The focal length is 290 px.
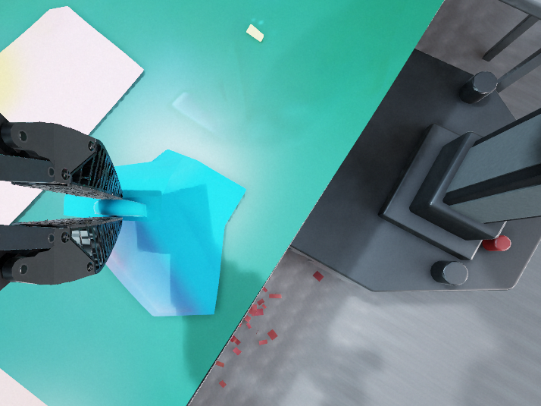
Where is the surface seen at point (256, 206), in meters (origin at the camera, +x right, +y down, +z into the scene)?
(-0.015, 0.004, 0.267)

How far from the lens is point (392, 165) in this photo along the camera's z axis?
0.762m

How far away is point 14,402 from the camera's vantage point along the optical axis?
222mm

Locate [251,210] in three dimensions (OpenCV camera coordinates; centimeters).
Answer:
(-1.9, 0.8, 26.6)

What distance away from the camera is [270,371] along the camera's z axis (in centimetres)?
91.8

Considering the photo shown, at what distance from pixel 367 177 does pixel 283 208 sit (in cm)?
53.6

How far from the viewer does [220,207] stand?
26.2cm

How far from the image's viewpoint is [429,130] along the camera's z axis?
0.752 metres

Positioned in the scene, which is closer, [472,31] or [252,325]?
[252,325]

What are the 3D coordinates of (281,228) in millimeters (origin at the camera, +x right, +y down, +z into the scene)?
(8, 25, 264)

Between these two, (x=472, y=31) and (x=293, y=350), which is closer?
(x=293, y=350)

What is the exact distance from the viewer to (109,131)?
272 millimetres

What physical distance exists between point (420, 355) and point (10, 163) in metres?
1.153

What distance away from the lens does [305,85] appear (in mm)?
289

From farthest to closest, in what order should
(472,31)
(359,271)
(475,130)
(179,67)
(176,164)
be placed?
(472,31)
(475,130)
(359,271)
(179,67)
(176,164)

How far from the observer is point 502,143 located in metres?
0.560

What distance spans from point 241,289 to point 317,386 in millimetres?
869

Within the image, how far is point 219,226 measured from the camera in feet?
0.849

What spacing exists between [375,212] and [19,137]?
28.80 inches

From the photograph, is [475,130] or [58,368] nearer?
[58,368]

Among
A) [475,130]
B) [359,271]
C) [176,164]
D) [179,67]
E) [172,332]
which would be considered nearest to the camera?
[176,164]

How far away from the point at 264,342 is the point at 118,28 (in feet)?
3.009

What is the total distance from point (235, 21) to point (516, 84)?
3.931ft
